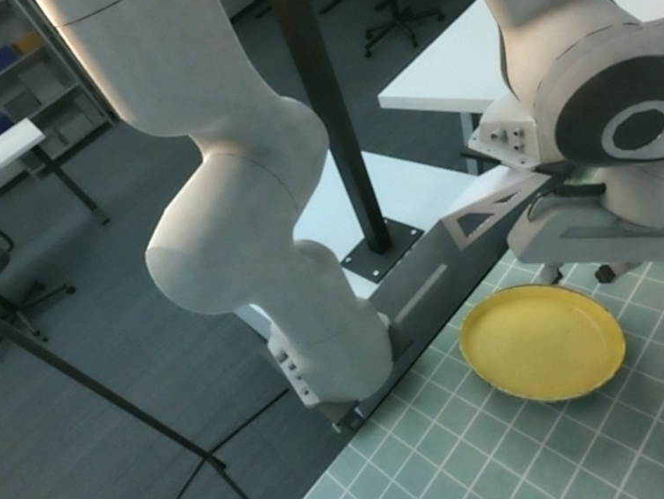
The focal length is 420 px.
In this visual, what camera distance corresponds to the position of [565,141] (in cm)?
34.5

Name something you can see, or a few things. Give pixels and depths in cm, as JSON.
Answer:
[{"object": "yellow plate", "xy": [579, 359], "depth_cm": 53.8}]

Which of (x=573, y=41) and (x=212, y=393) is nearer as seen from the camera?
(x=573, y=41)

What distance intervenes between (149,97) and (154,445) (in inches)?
65.82

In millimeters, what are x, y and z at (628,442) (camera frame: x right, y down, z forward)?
(338, 224, 491)

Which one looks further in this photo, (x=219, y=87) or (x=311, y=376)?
(x=311, y=376)

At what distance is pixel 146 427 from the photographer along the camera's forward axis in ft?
5.408

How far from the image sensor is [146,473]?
1499 mm

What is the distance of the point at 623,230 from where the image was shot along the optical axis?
442 millimetres

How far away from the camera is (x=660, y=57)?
0.306 meters

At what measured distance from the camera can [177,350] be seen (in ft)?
6.226

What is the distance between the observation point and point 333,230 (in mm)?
1128

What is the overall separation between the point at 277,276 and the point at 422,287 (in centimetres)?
68.7

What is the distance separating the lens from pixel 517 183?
0.889 meters

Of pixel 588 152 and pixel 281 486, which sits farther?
pixel 281 486

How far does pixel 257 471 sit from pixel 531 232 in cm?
130.1

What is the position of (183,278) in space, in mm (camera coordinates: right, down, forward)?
(-121, 24, 329)

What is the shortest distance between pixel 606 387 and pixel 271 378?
4.187 ft
